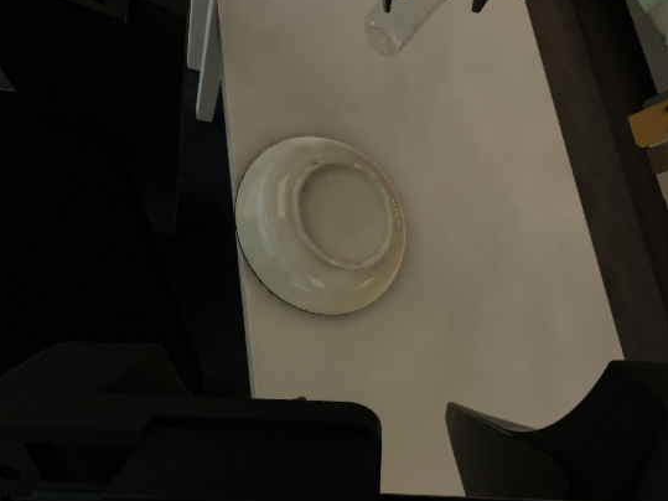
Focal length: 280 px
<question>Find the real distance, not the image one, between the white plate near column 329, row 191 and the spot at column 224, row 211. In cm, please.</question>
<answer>81.3 centimetres</answer>
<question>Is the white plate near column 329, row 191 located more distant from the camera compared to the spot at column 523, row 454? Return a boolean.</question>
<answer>true</answer>
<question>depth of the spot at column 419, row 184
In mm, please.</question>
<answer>362 millimetres</answer>
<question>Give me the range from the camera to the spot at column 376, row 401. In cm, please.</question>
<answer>27.6 centimetres</answer>
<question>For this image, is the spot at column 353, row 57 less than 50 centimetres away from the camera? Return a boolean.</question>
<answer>true</answer>
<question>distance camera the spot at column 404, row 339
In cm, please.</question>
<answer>30.5 centimetres</answer>
